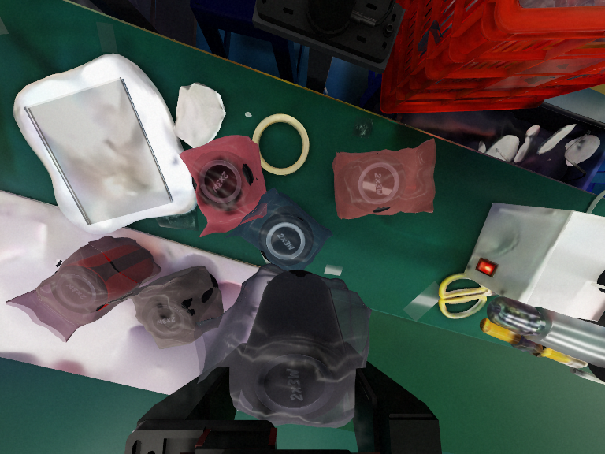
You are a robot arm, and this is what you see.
From the viewpoint of this photo, the white box at (540, 297) is 283 mm away.
Taking depth into account, the white box at (540, 297) and the dark grey packet at (280, 359) are 405 mm apart.
Looking at the dark grey packet at (280, 359) and the white rounded rectangular slab at (83, 130), what sits nearer the lens is the dark grey packet.
Point (510, 357) appears at a camera distance of 445 mm.
